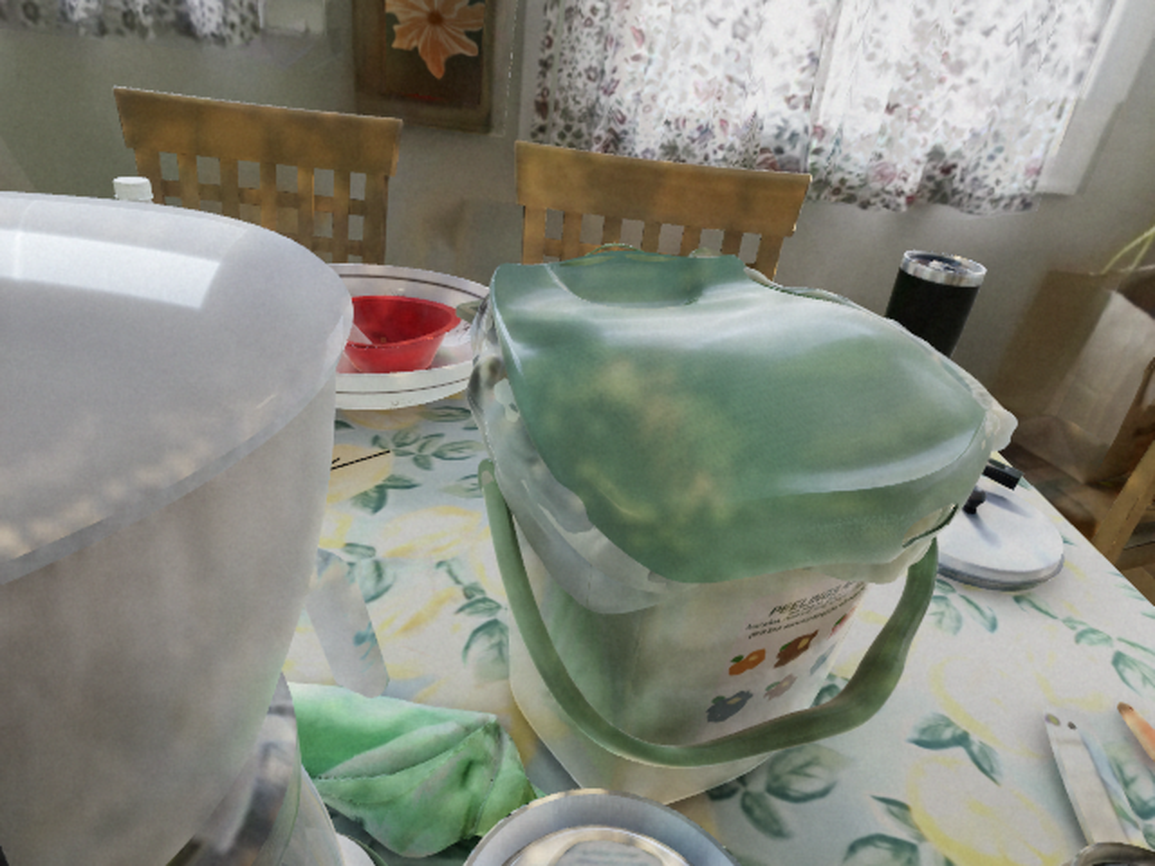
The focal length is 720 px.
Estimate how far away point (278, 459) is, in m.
0.11
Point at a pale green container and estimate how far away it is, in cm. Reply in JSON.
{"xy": [526, 462], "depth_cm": 26.3}
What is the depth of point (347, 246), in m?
1.21
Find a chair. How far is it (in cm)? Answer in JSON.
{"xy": [267, 123], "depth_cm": 114.6}
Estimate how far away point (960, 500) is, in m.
0.31
